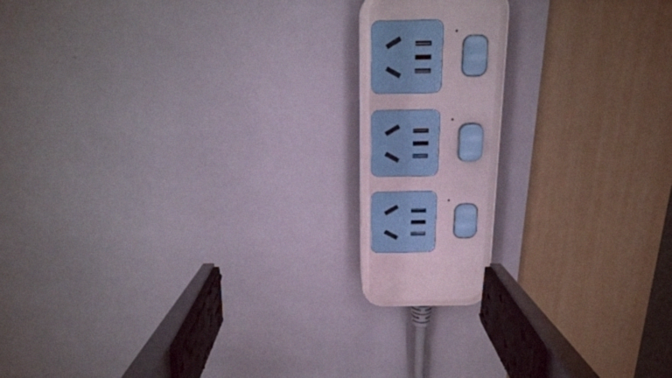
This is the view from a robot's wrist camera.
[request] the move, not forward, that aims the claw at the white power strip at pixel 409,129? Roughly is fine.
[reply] Right by 1 inch, then up by 2 inches.
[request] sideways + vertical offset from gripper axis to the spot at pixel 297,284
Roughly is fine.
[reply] The gripper should go 1 inch left and 2 inches down.
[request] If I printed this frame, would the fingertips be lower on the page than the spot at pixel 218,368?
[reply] No.
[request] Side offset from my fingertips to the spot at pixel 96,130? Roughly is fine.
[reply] Left by 5 inches.
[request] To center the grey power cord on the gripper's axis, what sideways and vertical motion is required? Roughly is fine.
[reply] Right by 2 inches, then down by 3 inches.
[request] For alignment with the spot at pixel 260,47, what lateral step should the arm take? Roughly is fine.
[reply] Left by 2 inches.
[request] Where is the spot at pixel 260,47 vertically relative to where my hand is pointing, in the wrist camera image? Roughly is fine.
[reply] Up by 3 inches.
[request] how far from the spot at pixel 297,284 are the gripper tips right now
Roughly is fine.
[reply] 5 inches.
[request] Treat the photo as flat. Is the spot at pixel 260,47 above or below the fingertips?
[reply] In the photo, the spot at pixel 260,47 is above the fingertips.
